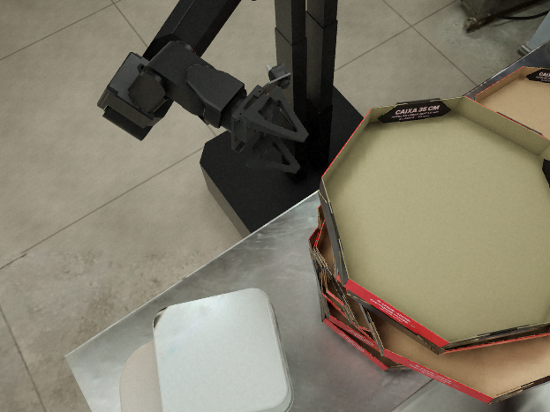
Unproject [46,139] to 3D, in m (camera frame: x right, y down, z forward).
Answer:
(-0.992, -0.287, 2.430)

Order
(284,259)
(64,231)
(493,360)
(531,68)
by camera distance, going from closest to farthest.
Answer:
(493,360)
(284,259)
(531,68)
(64,231)

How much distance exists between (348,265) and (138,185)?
1.690 metres

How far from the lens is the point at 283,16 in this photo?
131.8 centimetres

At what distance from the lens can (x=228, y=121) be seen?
31.40 inches

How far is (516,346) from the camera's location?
2.499 ft

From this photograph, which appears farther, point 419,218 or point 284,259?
point 284,259

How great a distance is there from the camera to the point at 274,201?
1958 mm

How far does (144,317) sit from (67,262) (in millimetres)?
1154

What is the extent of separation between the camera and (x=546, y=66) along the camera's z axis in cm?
137.9

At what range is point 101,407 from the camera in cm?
106.6

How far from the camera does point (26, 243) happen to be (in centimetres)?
221.0

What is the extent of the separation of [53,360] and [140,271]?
0.433 m

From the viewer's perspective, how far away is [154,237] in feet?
7.198

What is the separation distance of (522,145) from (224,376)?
22.34 inches

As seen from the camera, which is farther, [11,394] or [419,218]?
[11,394]

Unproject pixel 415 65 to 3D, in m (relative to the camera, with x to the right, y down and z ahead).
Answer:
(0.630, -0.629, 2.515)
